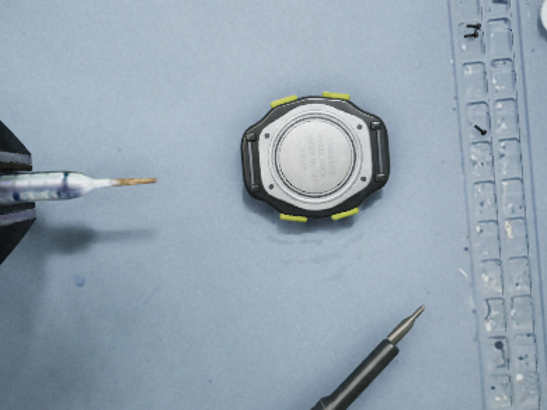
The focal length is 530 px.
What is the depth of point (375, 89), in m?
0.181
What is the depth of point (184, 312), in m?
0.192
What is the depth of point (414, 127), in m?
0.181
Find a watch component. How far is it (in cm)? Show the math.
Position in the image: (298, 153)
Edges: (259, 157), (371, 157)
Size in the image = 371 - 259 = 112 px
Physical size ~ 3.6 cm
Depth = focal length * physical size / size in the image = 530 * 3.6 / 112 = 17.0 cm
